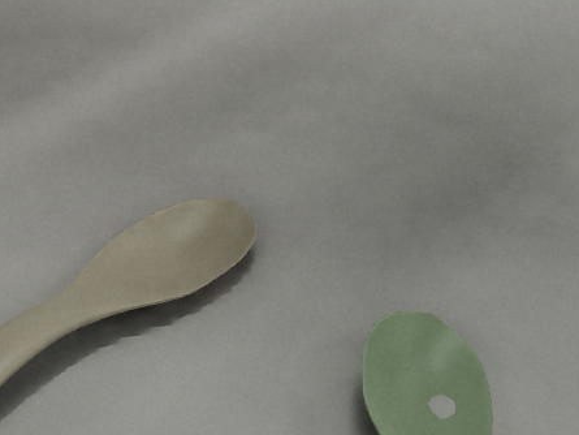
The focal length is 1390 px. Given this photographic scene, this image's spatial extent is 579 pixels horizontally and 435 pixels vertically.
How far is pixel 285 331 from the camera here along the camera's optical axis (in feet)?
1.284

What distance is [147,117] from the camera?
0.498 metres

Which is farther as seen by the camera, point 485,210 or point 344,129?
point 344,129

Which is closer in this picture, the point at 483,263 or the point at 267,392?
the point at 267,392

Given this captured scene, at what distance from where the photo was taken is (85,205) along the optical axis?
1.458 ft

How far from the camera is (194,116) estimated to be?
1.641ft

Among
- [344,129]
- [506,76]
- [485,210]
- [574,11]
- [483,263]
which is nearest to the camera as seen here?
[483,263]

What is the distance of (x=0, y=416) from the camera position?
35.4 cm

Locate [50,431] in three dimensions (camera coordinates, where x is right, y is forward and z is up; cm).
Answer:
(-6.1, 34.9, -5.4)

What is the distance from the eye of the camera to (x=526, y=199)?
18.12 inches

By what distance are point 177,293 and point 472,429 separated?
3.59 inches

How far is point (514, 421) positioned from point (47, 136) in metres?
0.204

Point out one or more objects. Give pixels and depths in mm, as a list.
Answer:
- cream spoon [142,259]: 412 mm
- light green spoon [414,347]: 379 mm

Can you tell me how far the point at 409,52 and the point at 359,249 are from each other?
14.8 centimetres

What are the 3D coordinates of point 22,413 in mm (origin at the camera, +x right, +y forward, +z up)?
(-69, 355, -51)

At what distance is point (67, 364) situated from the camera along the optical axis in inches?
14.70

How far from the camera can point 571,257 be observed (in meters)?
0.432

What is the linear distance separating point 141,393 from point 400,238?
0.110 m
